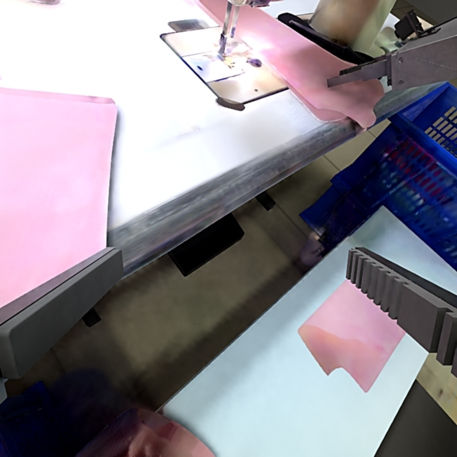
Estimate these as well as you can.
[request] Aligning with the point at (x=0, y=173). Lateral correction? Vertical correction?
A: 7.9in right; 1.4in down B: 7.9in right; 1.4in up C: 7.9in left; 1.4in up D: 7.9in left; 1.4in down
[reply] C
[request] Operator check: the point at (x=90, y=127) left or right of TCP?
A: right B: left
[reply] B
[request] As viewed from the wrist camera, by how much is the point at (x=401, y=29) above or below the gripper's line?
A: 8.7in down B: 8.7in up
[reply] B
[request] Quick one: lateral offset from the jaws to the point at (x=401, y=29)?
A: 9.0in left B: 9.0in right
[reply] B
